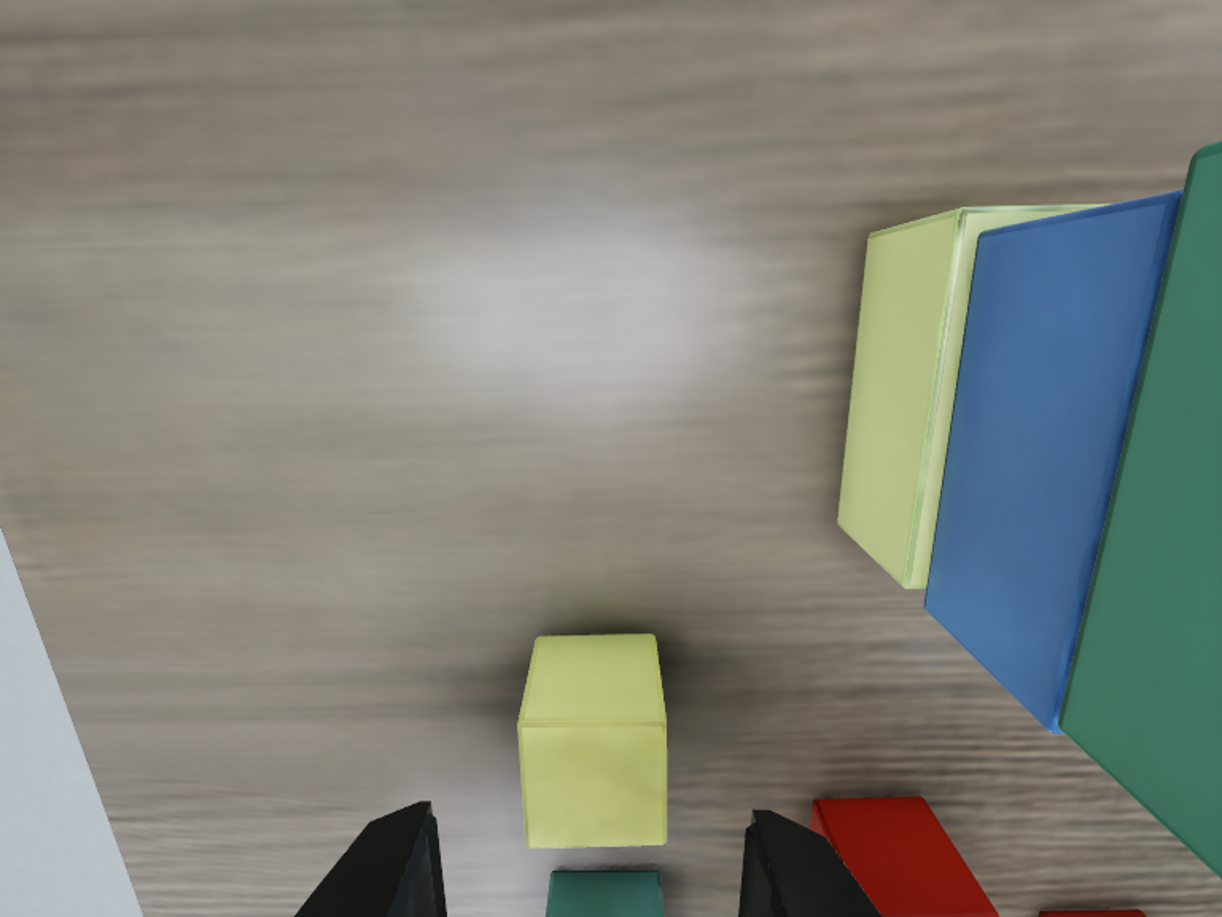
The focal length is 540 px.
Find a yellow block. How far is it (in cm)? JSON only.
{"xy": [589, 793], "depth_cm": 10.3}
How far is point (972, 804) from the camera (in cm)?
14.0
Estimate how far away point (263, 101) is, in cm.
9.6
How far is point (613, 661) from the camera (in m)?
0.115
